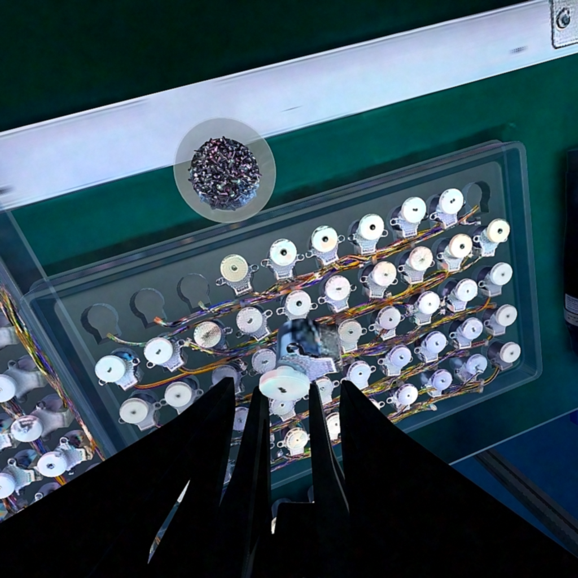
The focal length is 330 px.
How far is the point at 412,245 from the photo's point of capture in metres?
0.307

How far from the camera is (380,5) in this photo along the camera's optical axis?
27.8cm

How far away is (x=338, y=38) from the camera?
0.278 m

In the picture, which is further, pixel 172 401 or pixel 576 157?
pixel 576 157

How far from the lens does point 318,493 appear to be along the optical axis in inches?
4.71

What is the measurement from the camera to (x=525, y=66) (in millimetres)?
309

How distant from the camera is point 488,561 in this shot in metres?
0.041

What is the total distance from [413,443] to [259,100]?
0.279 meters

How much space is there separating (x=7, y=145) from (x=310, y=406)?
285 millimetres

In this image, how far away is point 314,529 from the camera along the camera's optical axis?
0.207 meters

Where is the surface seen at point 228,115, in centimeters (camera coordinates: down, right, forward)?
(-14.1, -4.9, 26.8)

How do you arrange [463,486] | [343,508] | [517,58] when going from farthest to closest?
[517,58], [343,508], [463,486]

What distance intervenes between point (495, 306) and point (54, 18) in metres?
0.450

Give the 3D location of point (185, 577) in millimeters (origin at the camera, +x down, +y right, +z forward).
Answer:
(68, -24, 77)

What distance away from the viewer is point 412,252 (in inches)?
11.62

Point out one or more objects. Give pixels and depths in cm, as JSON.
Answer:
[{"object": "stepper motor", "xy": [279, 256], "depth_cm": 27.0}, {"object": "white component", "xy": [385, 270], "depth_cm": 29.2}, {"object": "aluminium rail", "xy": [83, 158], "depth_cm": 25.5}]

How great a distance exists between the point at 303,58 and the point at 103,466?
0.308m

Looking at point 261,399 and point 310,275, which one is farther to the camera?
point 310,275
